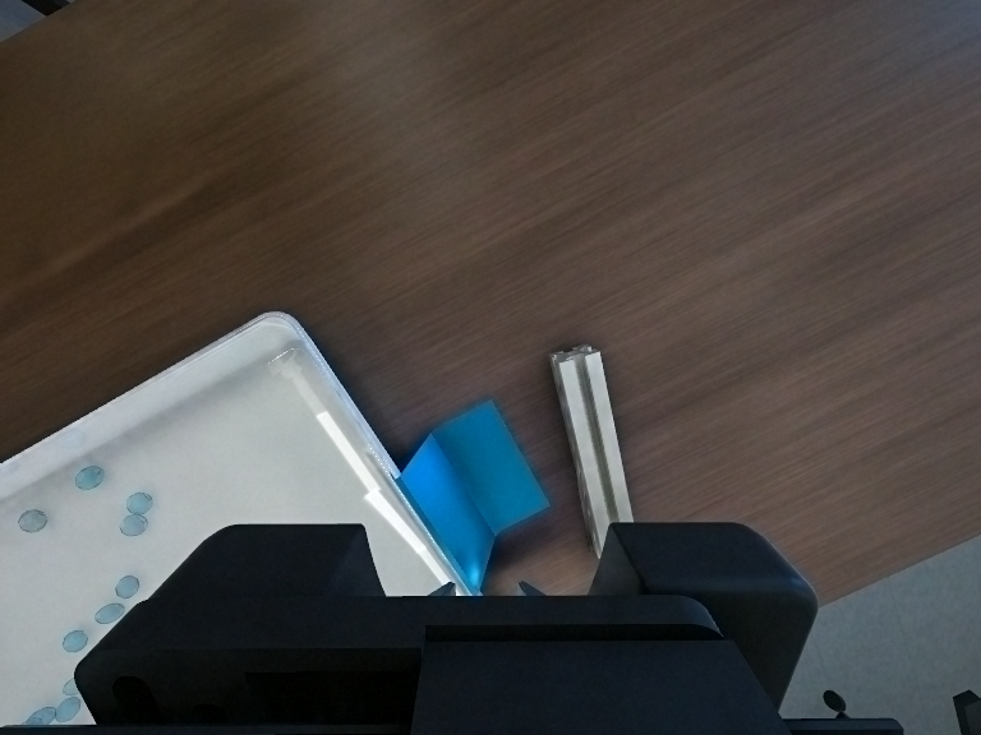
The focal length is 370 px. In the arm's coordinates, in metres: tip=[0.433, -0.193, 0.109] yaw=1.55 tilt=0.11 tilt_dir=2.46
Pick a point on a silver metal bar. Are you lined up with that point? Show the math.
Silver metal bar: at (597, 437)
Where the gripper would land: (479, 501)
Error right in the picture ≈ 0.057 m
Error up in the picture ≈ 0.043 m
Picture right, in the arm's axes = (cos(yaw), sin(yaw)) = (cos(1.55), sin(1.55)) = (0.021, 1.000)
Picture up, in the arm's axes = (-sin(yaw), cos(yaw)) = (-1.000, 0.021)
Move = error right × picture right + error up × picture up = 0.057 × (0.021, 1.000) + 0.043 × (-1.000, 0.021) = (-0.042, 0.058) m
New position = tip + move = (0.433, -0.193) + (-0.042, 0.058) = (0.391, -0.135) m
Length of the move = √((-0.042)² + 0.058²) = 0.072 m
Lined up (within 0.02 m)? 0.072 ≥ 0.02, so no
